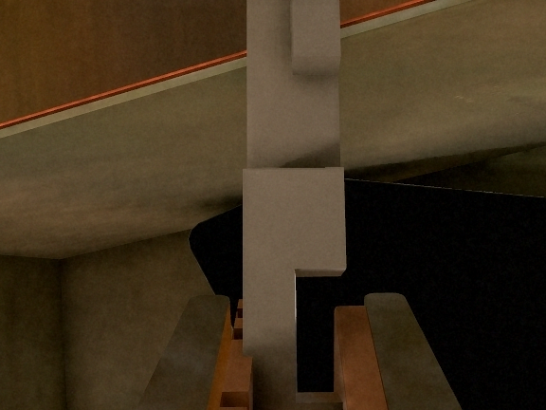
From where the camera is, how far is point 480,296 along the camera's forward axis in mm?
157

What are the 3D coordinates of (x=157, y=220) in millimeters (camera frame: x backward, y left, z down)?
(-201, 34, 5)

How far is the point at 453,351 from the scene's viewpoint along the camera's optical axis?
15.8 centimetres

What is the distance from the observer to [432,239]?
162 millimetres

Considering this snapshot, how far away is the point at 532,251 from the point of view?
0.155m

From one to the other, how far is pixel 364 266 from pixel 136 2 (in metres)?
0.137

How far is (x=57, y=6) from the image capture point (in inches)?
10.05

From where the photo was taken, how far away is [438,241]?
16.2 cm

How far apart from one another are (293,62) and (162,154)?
77 mm

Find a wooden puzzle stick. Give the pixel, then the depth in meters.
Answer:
(303, 237), 0.058 meters

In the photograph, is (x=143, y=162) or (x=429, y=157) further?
(x=429, y=157)

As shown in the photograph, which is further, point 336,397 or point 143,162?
point 143,162

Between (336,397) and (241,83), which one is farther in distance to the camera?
(241,83)

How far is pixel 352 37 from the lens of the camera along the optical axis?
0.314 ft

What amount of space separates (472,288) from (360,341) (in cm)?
10.6

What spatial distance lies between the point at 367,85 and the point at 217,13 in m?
0.131

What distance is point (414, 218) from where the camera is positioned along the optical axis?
16.4cm

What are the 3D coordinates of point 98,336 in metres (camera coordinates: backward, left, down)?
(-0.230, 0.058, 0.044)
